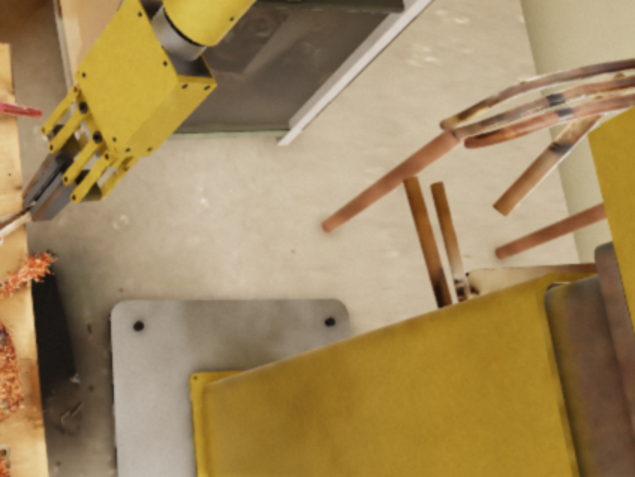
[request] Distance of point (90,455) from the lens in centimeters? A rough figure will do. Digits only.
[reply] 100
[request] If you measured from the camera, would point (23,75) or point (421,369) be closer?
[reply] point (421,369)
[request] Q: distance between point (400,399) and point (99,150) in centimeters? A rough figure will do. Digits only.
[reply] 34
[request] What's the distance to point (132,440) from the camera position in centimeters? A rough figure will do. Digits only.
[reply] 101
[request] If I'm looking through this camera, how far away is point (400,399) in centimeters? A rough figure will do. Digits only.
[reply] 61
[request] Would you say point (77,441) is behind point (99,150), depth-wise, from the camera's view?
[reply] Yes
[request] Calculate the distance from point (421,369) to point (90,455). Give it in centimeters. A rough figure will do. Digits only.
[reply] 64
